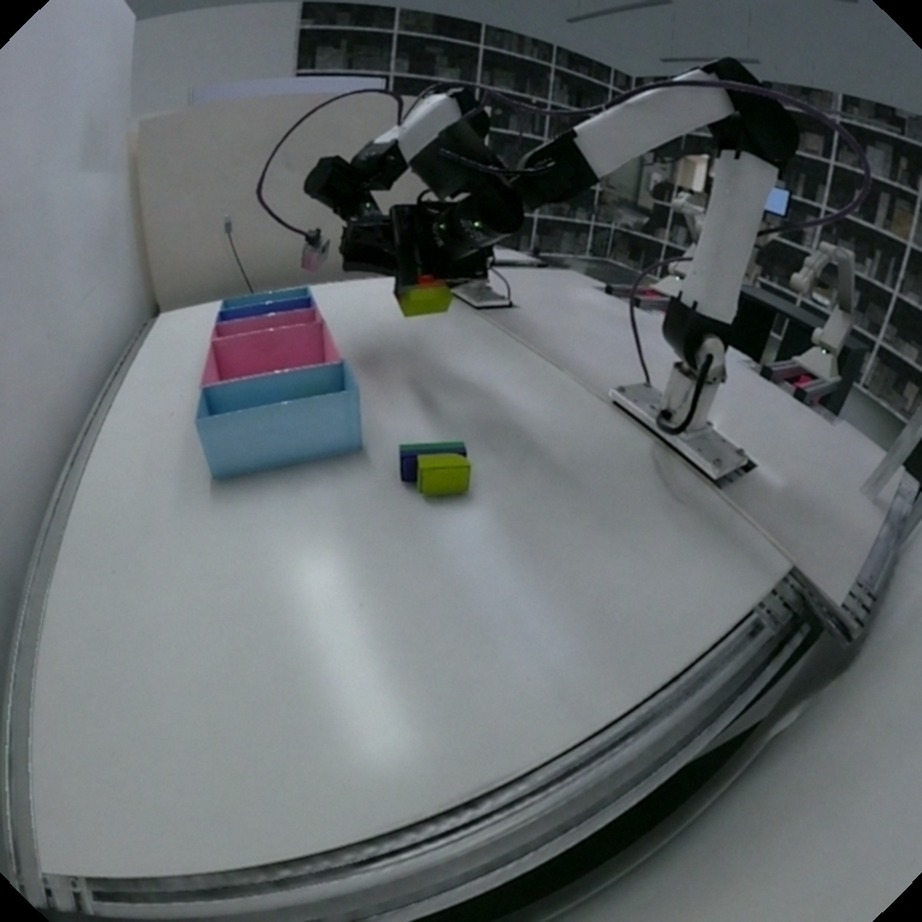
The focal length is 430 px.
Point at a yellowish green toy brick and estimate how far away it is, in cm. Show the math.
Location: (429, 304)
Opposite edges: (399, 305), (453, 297)
Size in pixels = sqrt((453 - 399)^2 + (305 - 297)^2) = 55 px
Physical size: about 7.1 cm
Distance = focal length * physical size / size in pixels = 430 * 7.1 / 55 = 55.5 cm
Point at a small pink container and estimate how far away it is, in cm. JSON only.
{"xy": [247, 323], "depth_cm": 57.7}
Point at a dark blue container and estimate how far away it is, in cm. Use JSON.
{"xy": [281, 307], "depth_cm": 65.4}
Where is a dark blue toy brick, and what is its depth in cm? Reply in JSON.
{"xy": [406, 459], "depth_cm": 39.6}
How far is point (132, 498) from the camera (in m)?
0.353
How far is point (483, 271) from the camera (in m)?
0.481
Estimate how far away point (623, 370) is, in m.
0.686
